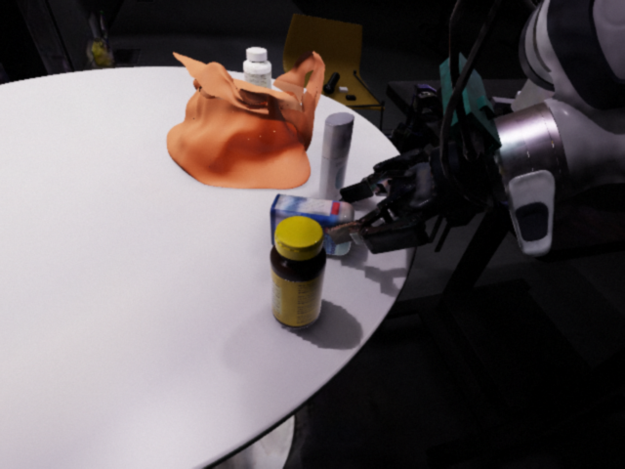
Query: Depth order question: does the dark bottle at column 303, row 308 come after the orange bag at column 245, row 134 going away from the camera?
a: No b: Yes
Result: a: No
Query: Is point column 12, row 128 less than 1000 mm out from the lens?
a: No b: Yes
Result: b: Yes
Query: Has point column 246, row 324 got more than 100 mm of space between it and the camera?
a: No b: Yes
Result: b: Yes
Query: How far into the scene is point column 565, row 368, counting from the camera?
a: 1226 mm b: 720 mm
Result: a: 1226 mm
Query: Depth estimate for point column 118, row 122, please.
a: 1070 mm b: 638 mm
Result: b: 638 mm
